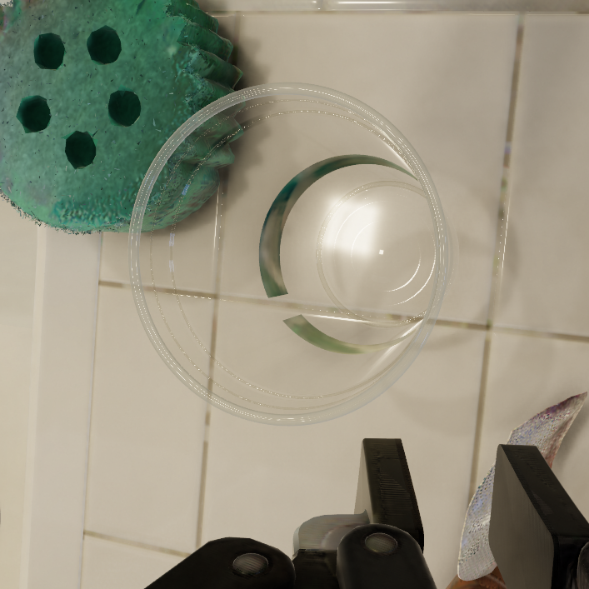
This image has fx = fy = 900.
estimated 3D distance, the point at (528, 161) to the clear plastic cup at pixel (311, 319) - 9.6 centimeters
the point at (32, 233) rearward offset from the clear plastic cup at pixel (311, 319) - 25.1 centimeters
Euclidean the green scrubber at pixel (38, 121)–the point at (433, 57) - 15.5 centimeters
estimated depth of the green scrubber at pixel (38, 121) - 35.7 centimeters
